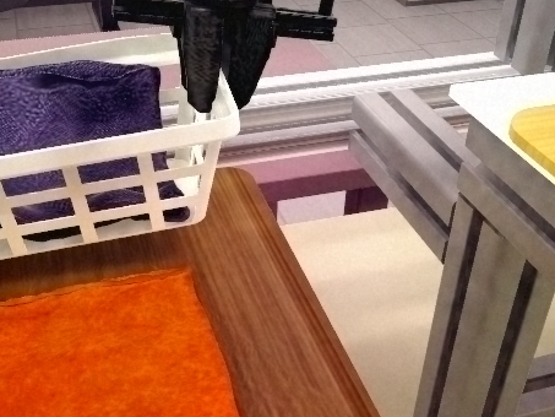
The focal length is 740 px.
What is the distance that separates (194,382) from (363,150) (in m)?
0.205

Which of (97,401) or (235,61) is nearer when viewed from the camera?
(97,401)

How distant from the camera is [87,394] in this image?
285 mm

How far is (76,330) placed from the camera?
31.2cm

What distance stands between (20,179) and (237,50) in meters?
0.122

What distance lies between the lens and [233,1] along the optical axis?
0.304 m

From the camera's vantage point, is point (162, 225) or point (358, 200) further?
point (358, 200)

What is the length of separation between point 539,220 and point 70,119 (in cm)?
22.2

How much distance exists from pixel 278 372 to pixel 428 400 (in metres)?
0.140

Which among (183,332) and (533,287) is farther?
(533,287)

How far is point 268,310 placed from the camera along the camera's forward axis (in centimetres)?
33.8

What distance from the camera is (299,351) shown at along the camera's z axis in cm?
31.7

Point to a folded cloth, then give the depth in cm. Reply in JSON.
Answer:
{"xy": [166, 375], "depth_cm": 29.2}

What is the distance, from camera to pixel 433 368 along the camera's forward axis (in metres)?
0.400

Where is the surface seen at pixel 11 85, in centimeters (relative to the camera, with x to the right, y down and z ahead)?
(-12.7, -5.9, 34.9)

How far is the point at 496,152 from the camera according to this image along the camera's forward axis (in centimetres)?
31.4

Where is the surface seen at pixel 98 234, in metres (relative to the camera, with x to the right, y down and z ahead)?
(-0.083, 0.012, 0.338)

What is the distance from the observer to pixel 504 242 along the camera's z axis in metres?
0.321
